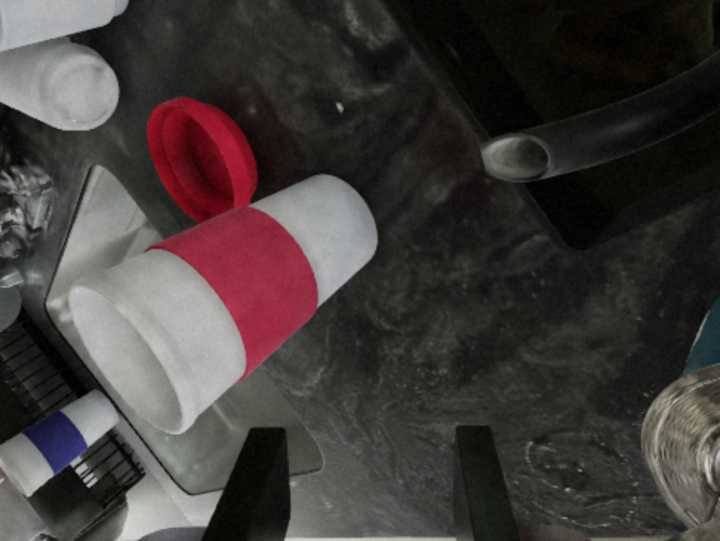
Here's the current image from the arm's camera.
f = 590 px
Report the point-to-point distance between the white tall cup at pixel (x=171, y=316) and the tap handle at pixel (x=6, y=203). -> 0.428 m
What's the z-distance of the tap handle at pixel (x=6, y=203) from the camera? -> 0.600 m
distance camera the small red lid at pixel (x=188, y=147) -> 0.461 m
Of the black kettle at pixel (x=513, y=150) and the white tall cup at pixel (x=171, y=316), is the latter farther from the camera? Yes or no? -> yes
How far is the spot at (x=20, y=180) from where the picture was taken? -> 0.669 m
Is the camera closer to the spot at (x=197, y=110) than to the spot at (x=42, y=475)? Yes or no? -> yes
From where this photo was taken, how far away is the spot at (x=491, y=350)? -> 0.363 m
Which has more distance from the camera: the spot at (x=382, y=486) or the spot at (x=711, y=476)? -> the spot at (x=382, y=486)
